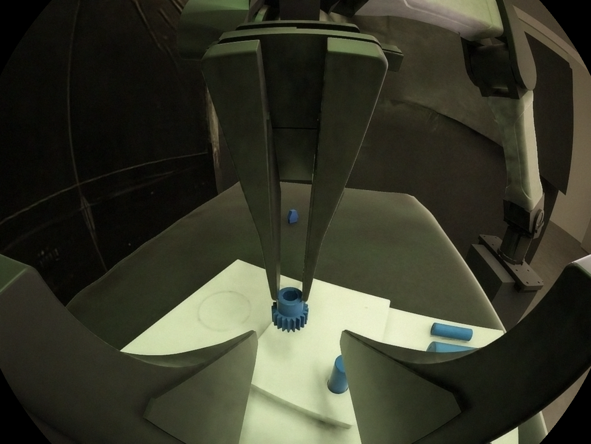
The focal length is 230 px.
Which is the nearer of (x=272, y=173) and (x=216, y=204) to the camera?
(x=272, y=173)

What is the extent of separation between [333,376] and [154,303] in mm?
228

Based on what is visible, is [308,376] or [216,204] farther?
[216,204]

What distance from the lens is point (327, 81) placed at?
65 millimetres

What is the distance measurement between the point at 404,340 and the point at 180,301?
261 millimetres

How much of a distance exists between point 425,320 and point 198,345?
247 mm

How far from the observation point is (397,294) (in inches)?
10.56

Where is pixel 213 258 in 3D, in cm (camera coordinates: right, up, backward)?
(-12.8, -5.7, -33.5)

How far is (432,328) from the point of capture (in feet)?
0.636

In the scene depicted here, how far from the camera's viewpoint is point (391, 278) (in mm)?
301

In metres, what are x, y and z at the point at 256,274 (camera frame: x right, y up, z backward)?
(-0.052, -0.071, -0.295)

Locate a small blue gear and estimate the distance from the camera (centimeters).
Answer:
[291,298], 12.9 centimeters

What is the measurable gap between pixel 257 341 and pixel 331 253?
264mm

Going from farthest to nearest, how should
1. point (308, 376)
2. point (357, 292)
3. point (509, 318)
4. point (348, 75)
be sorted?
point (509, 318)
point (357, 292)
point (308, 376)
point (348, 75)

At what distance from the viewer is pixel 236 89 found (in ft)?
0.223

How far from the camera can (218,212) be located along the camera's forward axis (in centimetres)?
50.5

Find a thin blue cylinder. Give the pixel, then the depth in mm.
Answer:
[439,328], 187 mm

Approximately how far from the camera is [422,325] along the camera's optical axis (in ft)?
0.685

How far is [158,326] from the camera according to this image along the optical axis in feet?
0.645
